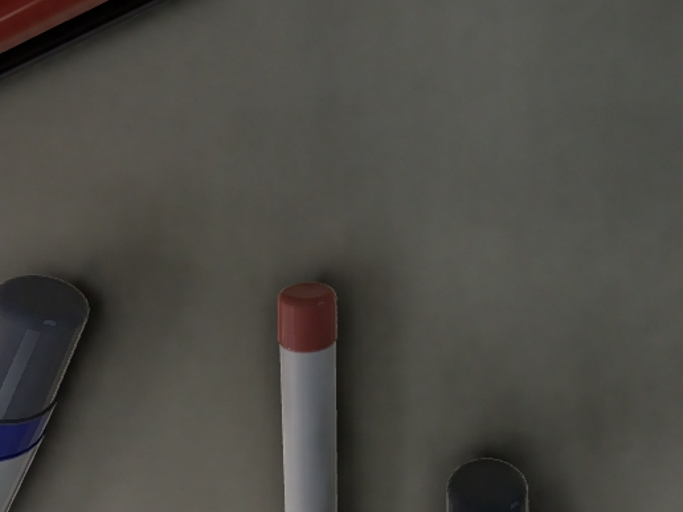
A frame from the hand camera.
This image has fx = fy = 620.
Q: Find the distance between the blue marker at 16,396 and the camera. Give it in metres.
A: 0.102 m from the camera.
Q: Order the red white pen at 307,331 and the spot at pixel 25,490 by distance to the camera: which is closest?
A: The red white pen at 307,331 is nearer.
Q: So how far away from us is the spot at pixel 56,5 in this picture in metres?
A: It's 0.084 m away.
Q: How far is the red white pen at 307,331 located from the blue marker at 16,396 in metres?
A: Best guess: 0.043 m.
Q: Can you measure the spot at pixel 516,508 to the spot at pixel 25,490 in metres?
A: approx 0.089 m
Q: Could you figure out which of the spot at pixel 315,303 and the spot at pixel 238,443 is farther away?
A: That would be the spot at pixel 238,443.
Q: For this image, determine the depth of the spot at pixel 516,508. Give it in metres.
A: 0.094 m.
